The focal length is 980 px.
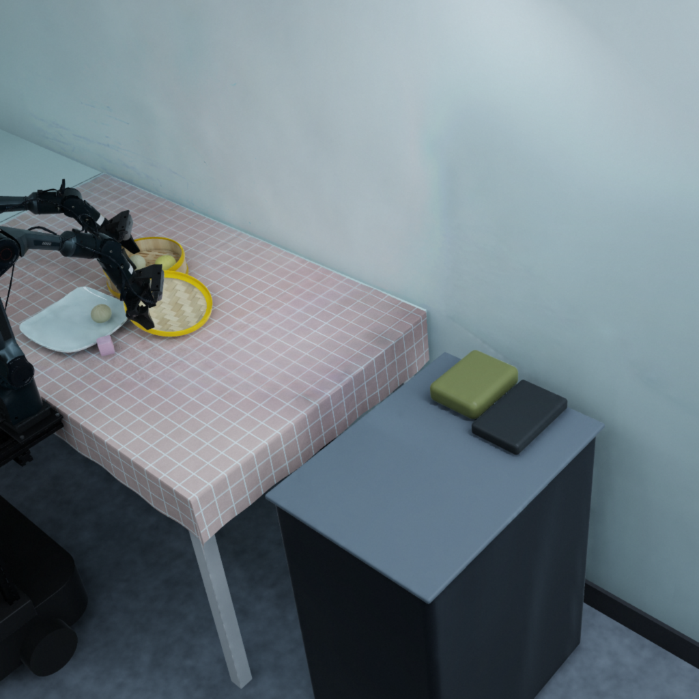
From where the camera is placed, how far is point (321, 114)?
2345 mm

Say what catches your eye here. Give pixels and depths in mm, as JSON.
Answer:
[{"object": "dark case", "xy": [510, 428], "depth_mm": 2025}, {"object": "olive case", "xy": [489, 381], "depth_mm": 2119}]

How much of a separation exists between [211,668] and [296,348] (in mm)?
882

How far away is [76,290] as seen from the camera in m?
2.603

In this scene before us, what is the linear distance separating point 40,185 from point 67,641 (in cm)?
148.8

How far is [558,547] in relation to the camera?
213.2 centimetres

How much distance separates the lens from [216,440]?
2108 mm

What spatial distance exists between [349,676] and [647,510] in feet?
2.559

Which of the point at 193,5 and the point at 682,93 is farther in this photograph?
the point at 193,5

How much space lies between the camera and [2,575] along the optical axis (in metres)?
2.395

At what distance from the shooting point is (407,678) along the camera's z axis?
1972 millimetres

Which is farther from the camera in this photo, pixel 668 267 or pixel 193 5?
pixel 193 5

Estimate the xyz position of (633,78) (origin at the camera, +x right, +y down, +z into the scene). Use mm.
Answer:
(500, -478, 1721)

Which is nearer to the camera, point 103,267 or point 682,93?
point 682,93

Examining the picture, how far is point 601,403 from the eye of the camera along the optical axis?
2184mm

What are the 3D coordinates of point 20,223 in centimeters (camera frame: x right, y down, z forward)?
(-100.9, -38.6, 299.3)

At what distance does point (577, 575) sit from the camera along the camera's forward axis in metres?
2.289

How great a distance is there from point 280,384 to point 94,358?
493mm
